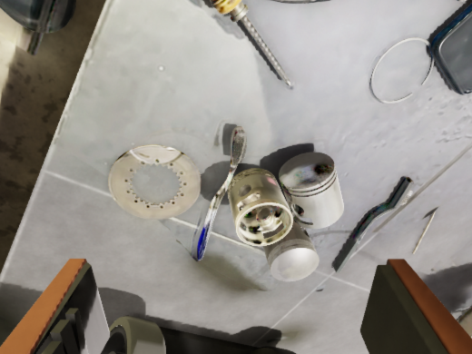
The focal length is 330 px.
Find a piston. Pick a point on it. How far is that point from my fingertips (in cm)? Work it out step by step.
Where the fingertips would meet: pixel (236, 299), depth ≈ 9.1 cm
Piston: pixel (263, 217), depth ≈ 36.5 cm
Forward = object depth - fingertip depth = 36.5 - 9.1 = 27.4 cm
Right of the fingertips ≈ 3.6 cm
Down from the fingertips ≈ -0.1 cm
Total distance = sqrt(forward^2 + right^2 + down^2) = sqrt(27.4^2 + 3.6^2 + (-0.1)^2) = 27.6 cm
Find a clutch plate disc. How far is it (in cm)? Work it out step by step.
Pixel: (151, 154)
Opposite edges: (108, 181), (201, 181)
Apparent size = 201 - 108 = 93 px
True size ≈ 9.7 cm
Distance from the camera = focal length * true size / apparent size = 330 * 9.7 / 93 = 34.4 cm
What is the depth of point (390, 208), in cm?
41.4
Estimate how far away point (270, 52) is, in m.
0.280
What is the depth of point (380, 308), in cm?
8.3
